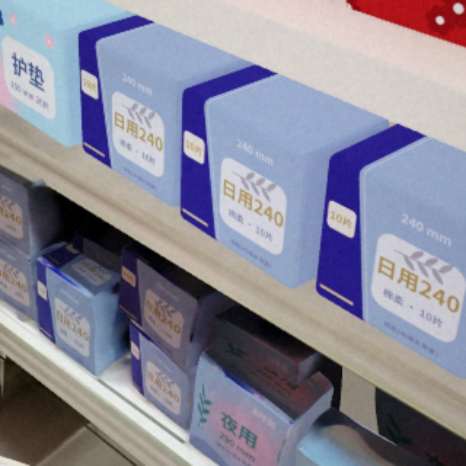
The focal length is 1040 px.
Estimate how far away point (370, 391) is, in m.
1.250
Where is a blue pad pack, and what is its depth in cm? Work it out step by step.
Pixel: (88, 302)
Opposite edges: (66, 244), (97, 377)
Span in the image = √((97 - 66)² + (377 - 244)²) = 137 px
Real span ≈ 17.0 cm
Distance from the camera = focal length · real span / span in the image = 1040 · 17.0 / 137 = 129.1 cm
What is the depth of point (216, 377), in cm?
109.6
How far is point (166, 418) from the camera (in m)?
1.216
